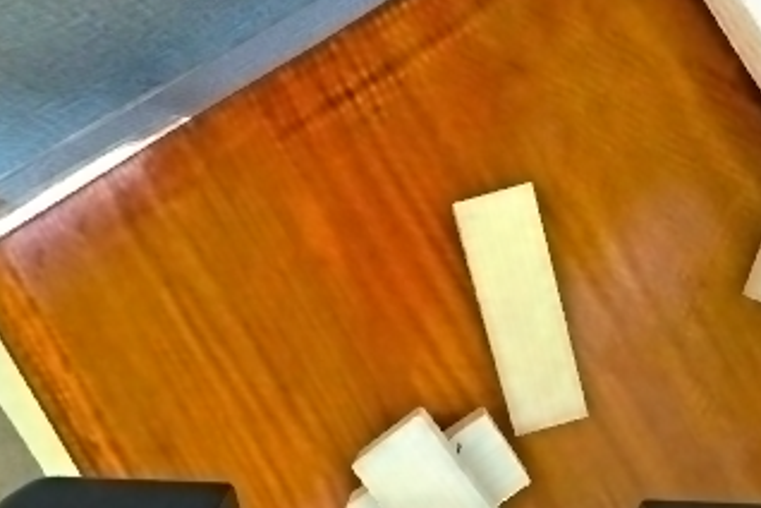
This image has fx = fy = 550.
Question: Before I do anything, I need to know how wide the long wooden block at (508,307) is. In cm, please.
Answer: approx. 2.9 centimetres

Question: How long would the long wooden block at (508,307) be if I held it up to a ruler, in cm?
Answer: approx. 9.1 centimetres

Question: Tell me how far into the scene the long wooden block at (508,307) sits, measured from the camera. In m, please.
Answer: approx. 0.203 metres

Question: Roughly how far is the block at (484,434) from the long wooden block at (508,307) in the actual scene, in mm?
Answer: approx. 46 millimetres

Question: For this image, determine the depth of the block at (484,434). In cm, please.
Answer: approx. 19.8 centimetres

